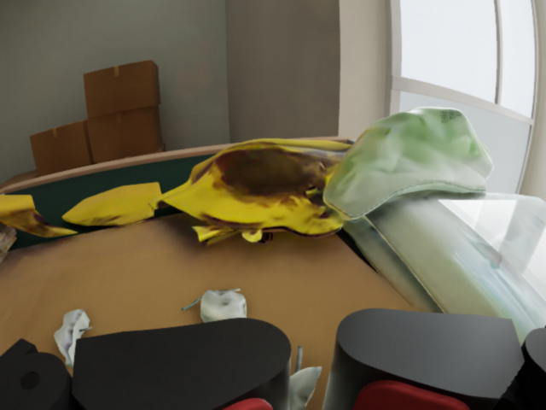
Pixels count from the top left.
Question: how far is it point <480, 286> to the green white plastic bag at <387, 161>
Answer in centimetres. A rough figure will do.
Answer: 15 centimeters

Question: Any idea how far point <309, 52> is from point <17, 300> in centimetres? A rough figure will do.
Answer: 98 centimeters

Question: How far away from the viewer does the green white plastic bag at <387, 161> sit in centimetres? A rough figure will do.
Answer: 22 centimeters

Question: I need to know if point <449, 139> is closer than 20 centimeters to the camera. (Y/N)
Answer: N

